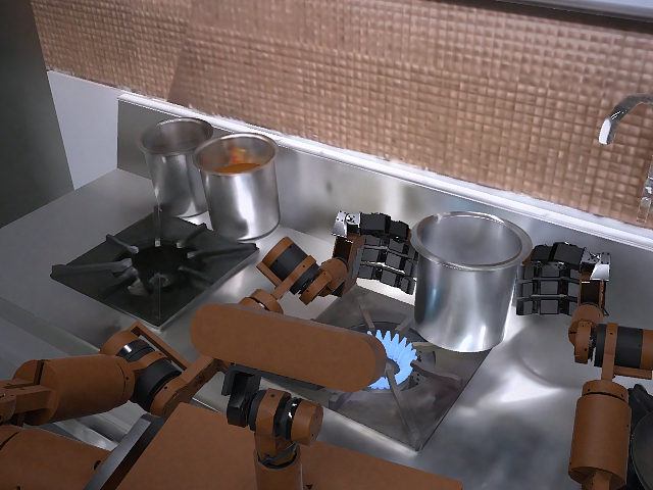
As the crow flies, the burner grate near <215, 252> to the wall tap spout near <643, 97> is 104 centimetres.
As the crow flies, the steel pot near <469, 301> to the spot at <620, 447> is 44 centimetres.
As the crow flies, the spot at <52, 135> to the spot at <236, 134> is 99 centimetres.
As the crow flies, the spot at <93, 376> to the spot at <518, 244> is 81 centimetres.
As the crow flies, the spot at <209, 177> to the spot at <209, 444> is 111 centimetres.
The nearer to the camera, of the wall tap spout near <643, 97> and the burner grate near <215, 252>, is the wall tap spout.
